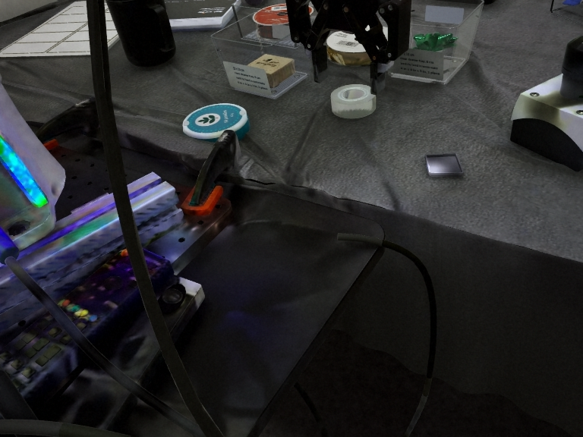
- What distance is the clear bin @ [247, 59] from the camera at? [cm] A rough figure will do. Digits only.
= 63
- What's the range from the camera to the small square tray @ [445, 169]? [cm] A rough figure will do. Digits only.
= 50
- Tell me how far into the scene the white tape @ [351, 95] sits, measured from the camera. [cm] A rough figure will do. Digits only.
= 63
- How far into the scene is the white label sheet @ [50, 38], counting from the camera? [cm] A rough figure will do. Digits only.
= 96
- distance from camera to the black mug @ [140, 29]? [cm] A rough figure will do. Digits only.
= 75
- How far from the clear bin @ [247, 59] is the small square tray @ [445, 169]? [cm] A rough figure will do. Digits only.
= 29
